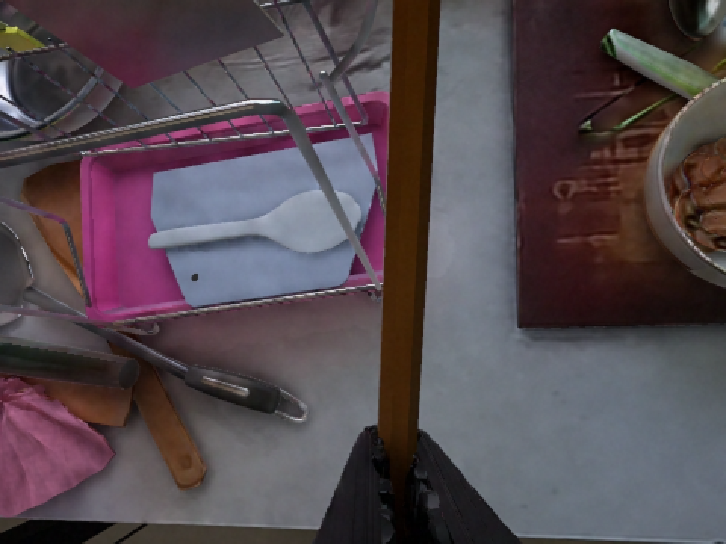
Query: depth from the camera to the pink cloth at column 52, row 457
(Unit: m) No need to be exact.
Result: 0.40 m.
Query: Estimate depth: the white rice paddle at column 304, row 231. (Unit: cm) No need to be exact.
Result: The white rice paddle at column 304, row 231 sits about 37 cm away.
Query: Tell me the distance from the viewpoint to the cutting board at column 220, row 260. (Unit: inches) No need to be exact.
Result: It's about 15 in away.
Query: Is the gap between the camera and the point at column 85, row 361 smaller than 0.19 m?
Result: no
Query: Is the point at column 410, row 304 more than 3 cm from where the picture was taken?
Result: yes
